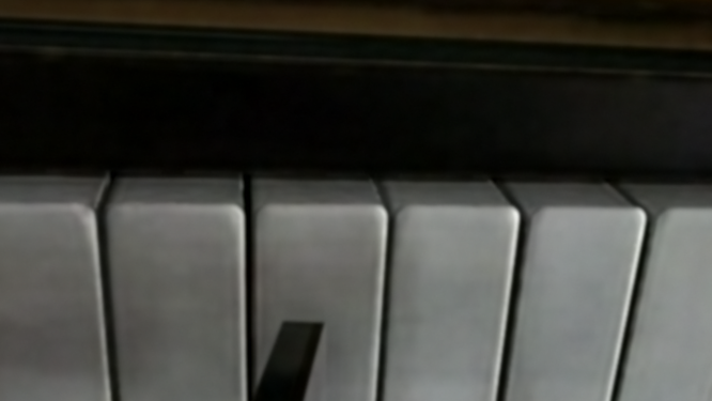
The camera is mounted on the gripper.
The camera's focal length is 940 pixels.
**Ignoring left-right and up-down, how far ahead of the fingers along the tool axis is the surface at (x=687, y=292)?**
1.0 cm.

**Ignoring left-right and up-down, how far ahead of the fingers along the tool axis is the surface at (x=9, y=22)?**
0.9 cm.

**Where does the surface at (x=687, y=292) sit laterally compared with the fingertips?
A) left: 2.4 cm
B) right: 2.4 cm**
B)

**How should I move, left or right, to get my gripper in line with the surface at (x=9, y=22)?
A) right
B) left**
B)

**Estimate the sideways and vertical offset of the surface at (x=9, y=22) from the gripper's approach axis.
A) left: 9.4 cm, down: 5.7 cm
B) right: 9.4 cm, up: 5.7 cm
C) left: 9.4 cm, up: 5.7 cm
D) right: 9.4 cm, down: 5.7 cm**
C)

